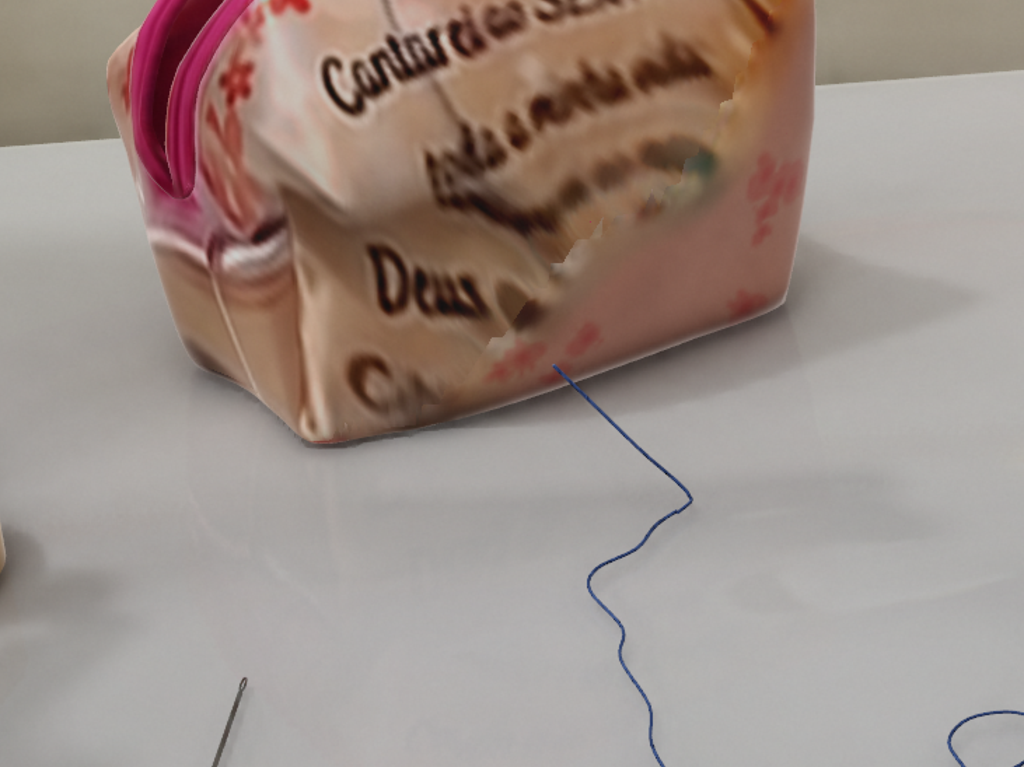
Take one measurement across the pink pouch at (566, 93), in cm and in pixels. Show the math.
Physical size ≈ 13.5 cm
Opposite edges: (141, 212), (816, 24)
Size in the image = sqrt((816 - 141)^2 + (212 - 24)^2) = 701 px
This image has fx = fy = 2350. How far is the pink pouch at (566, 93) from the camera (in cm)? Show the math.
Depth = focal length * physical size / size in the image = 2350 * 13.5 / 701 = 45.3 cm
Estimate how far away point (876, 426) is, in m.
0.43
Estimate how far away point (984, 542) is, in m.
0.38
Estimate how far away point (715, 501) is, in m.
0.41
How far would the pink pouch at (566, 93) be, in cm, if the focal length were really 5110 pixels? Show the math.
Depth = focal length * physical size / size in the image = 5110 * 13.5 / 701 = 98.4 cm
